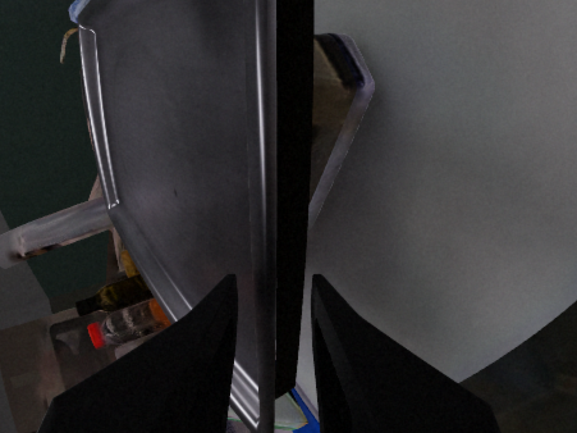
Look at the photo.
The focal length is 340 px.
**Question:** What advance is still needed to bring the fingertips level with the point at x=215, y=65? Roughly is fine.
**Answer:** Roughly 4 cm ahead of the tips.

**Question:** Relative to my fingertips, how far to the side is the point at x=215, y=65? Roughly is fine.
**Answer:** Something like 2 cm to the left.

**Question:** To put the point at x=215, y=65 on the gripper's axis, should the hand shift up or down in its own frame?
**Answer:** It's up in the gripper's frame.

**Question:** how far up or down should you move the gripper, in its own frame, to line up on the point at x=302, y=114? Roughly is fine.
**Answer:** Move the gripper 6 cm up.

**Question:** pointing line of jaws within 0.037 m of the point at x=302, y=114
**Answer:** no

